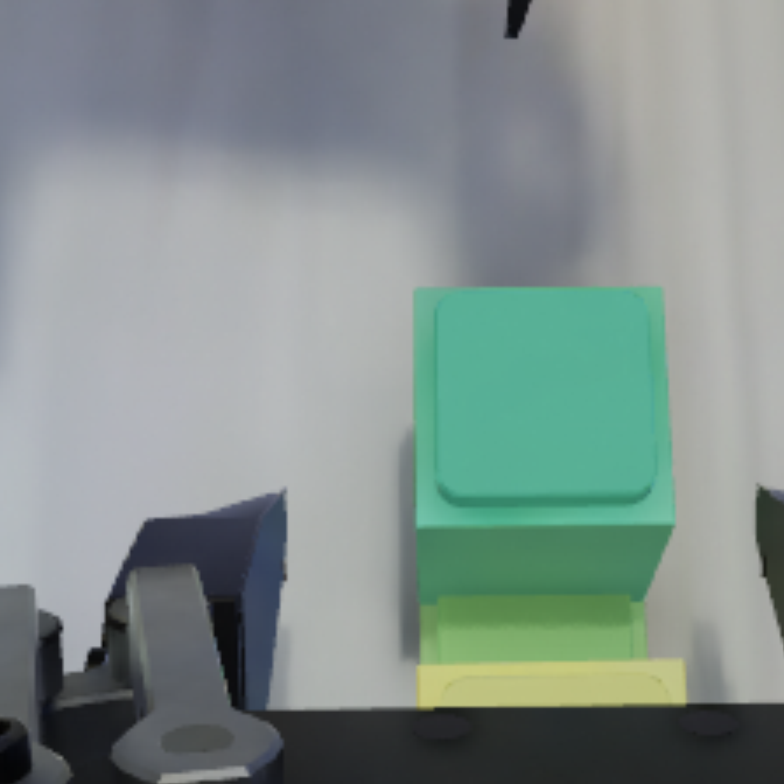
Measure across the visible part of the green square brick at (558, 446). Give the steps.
True size ~ 3.2 cm
Edges: (413, 446), (672, 446)
Apparent size = 672 - 413 = 259 px
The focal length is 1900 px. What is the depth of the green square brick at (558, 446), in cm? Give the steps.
Depth = focal length * true size / apparent size = 1900 * 3.2 / 259 = 23.5 cm
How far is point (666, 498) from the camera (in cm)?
23.0
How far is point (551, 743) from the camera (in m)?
0.139
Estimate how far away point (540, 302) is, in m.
0.234
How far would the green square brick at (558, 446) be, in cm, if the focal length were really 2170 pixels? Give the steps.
Depth = focal length * true size / apparent size = 2170 * 3.2 / 259 = 26.8 cm
